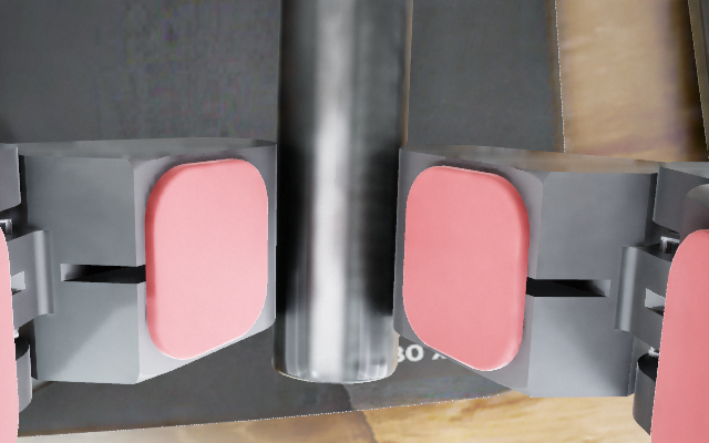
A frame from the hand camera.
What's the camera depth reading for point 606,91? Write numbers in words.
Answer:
Eight inches.
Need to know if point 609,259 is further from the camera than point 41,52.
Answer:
No.
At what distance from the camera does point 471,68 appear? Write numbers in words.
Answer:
Eight inches.
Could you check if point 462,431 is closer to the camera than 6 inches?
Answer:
No.
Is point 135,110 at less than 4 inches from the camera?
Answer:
No.
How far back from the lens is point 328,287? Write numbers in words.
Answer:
Six inches.
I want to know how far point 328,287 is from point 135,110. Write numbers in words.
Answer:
Four inches.
